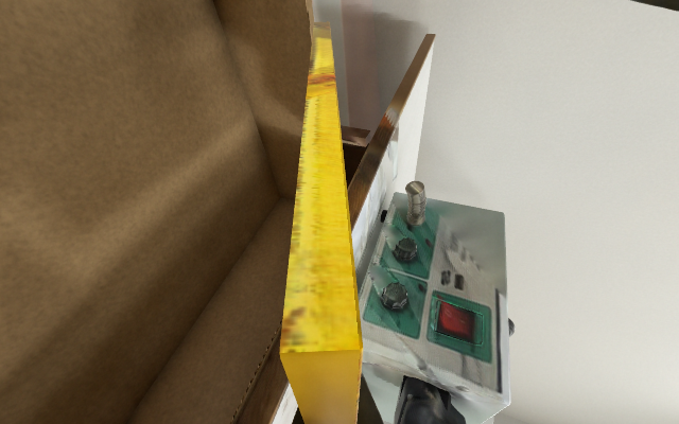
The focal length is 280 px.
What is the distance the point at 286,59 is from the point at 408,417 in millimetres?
286

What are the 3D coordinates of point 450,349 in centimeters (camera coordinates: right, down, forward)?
(8.9, 11.0, 22.4)

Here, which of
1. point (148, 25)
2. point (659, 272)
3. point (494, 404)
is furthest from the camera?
point (659, 272)

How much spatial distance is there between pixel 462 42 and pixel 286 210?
50.4cm

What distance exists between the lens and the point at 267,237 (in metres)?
0.326

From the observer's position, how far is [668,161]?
1.915ft

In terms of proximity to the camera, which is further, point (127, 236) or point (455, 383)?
point (455, 383)

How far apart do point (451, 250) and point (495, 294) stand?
0.056 metres

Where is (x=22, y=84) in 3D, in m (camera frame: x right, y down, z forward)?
(-0.145, -0.059, 0.128)

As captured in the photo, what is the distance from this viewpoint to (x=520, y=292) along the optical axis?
3.516 ft

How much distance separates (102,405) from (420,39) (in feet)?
2.333

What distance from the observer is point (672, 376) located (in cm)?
112.7

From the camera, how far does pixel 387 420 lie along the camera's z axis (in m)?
0.367

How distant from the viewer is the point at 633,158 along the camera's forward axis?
23.71 inches

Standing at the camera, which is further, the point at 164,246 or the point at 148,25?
the point at 164,246

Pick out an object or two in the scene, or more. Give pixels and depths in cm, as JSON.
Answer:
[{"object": "flat yellow box", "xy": [320, 209], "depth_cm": 4.9}]

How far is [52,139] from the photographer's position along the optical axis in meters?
0.142

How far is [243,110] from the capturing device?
0.881 ft
